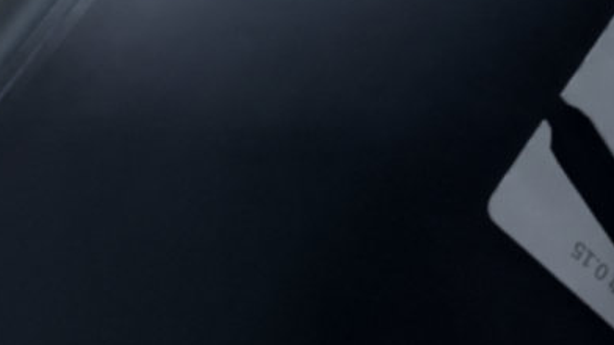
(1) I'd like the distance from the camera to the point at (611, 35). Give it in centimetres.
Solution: 16.7 cm, roughly.
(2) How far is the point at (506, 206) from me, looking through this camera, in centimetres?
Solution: It's roughly 16.2 cm from the lens.
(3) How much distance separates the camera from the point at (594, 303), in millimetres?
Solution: Maybe 170 mm.
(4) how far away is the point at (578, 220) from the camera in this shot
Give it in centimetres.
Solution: Looks like 16.7 cm.
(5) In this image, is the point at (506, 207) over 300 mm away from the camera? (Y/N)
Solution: N.
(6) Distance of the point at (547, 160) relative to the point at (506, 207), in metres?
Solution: It comes to 0.010 m.
